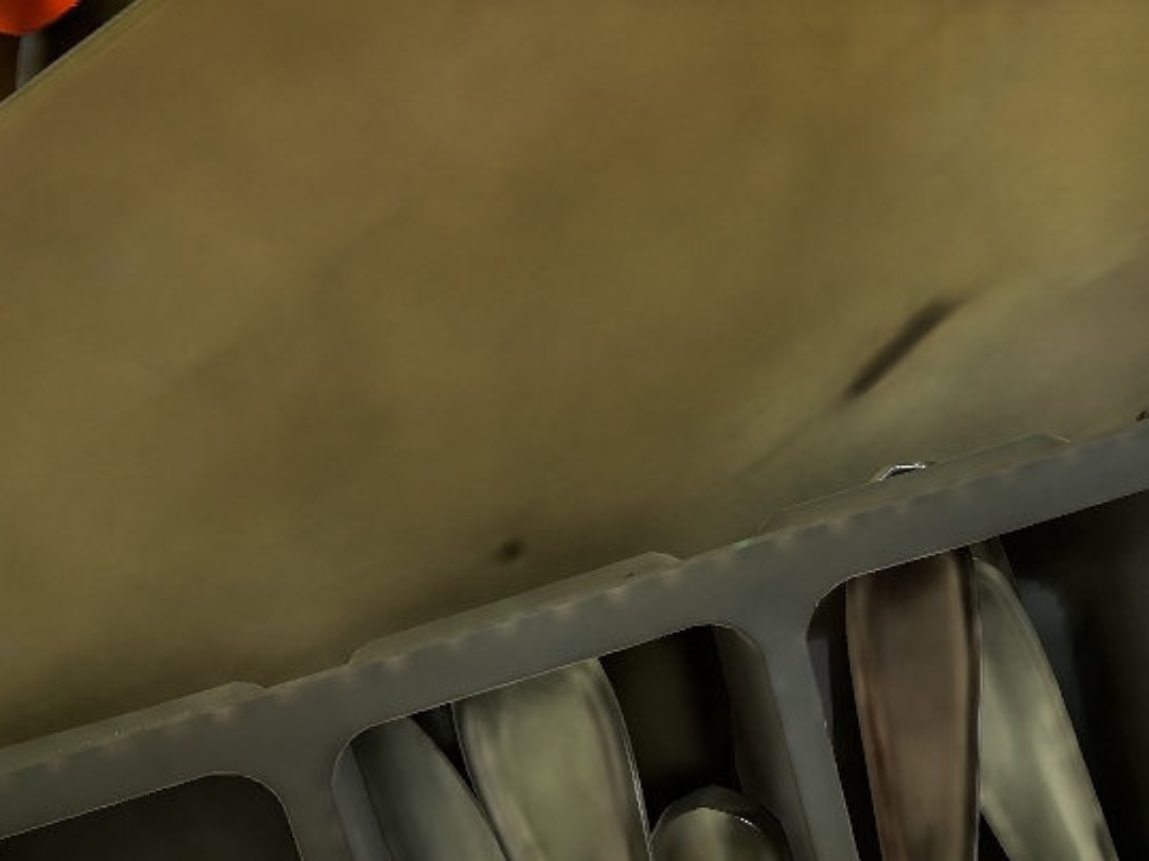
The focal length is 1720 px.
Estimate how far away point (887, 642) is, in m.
0.256
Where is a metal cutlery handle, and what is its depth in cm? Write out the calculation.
Location: (1028, 753)
Edges: (980, 766), (1074, 734)
Size in the image = sqrt((1074 - 980)^2 + (766 - 734)^2) = 99 px
Actual size: about 1.5 cm
Distance from the camera = focal length * actual size / size in the image = 1720 * 1.5 / 99 = 26.1 cm
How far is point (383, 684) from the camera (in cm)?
21.9
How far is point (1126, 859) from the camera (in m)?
0.280
